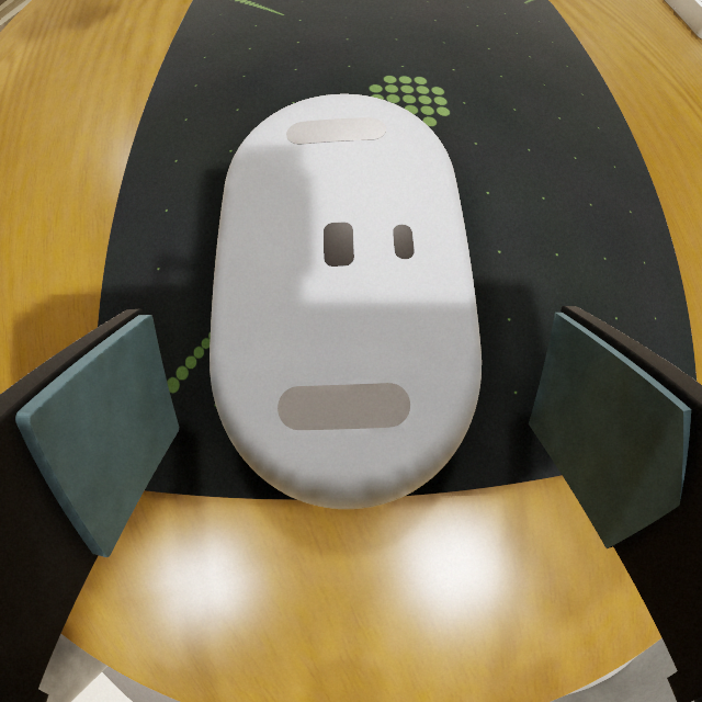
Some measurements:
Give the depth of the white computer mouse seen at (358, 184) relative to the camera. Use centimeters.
7.3
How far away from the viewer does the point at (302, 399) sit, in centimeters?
6.5
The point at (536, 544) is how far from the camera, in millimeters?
87
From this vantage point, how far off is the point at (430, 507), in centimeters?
8.9
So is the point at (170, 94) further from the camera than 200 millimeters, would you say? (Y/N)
N
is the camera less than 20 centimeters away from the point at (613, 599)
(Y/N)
Y
